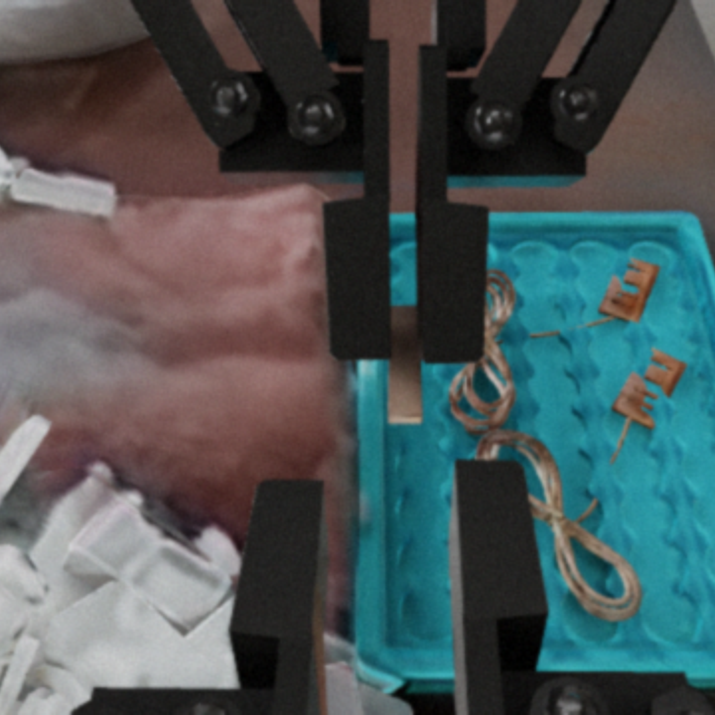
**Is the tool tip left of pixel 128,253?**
No.

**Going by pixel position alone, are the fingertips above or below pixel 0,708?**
Above.

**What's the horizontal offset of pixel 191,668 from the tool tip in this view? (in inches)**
1.2 in to the left.

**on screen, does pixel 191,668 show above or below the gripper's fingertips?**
Below.

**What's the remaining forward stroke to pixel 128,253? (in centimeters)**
13.4 cm.

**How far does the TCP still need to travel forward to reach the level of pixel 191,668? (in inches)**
0.3 in.

